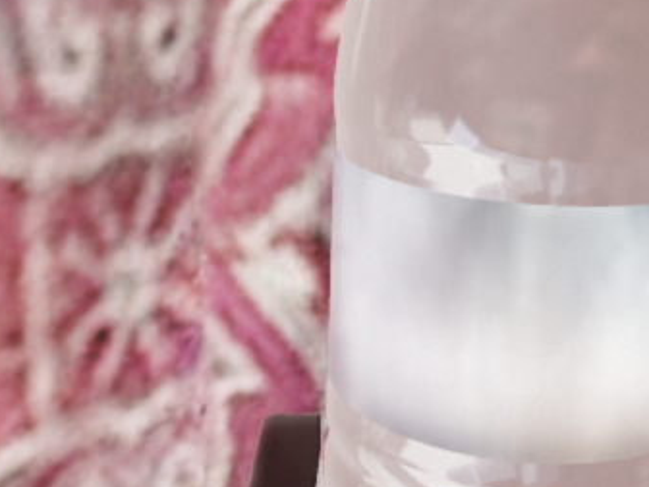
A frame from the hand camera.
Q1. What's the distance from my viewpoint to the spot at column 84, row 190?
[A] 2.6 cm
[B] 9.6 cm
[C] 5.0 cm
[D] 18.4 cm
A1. D

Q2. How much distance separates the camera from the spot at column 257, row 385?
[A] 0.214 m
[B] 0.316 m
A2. A

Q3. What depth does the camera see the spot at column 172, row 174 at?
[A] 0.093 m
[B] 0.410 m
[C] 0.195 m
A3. C

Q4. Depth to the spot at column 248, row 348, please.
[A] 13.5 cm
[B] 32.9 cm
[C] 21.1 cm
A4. C

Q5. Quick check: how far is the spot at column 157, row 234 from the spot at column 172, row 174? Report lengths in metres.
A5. 0.009 m

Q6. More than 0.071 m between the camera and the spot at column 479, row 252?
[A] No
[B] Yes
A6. B

